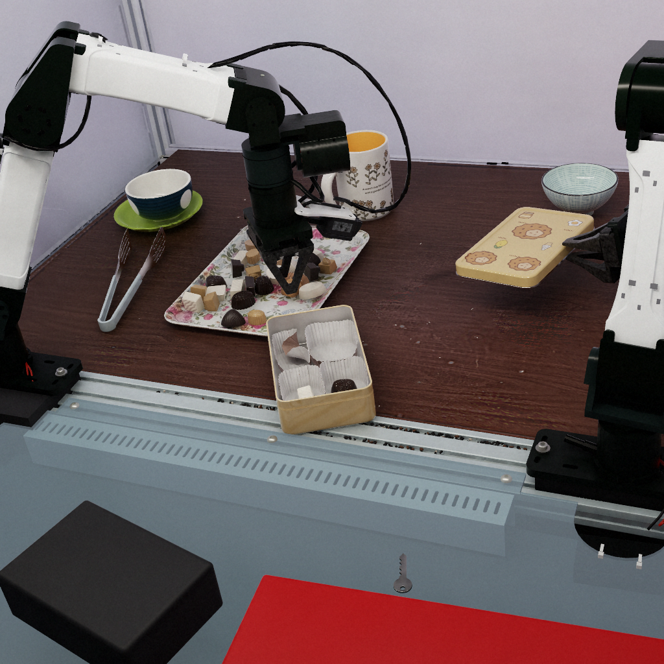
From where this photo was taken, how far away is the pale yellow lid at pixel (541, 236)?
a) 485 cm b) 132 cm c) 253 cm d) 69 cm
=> b) 132 cm
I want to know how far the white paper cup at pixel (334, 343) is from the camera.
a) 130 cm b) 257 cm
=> a) 130 cm
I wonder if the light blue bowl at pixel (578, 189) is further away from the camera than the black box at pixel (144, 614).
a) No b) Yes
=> b) Yes
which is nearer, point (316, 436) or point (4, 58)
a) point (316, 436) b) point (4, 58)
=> a) point (316, 436)
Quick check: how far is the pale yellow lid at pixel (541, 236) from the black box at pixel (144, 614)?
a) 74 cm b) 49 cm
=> a) 74 cm
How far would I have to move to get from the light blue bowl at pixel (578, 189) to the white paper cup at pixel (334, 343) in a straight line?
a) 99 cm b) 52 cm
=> b) 52 cm
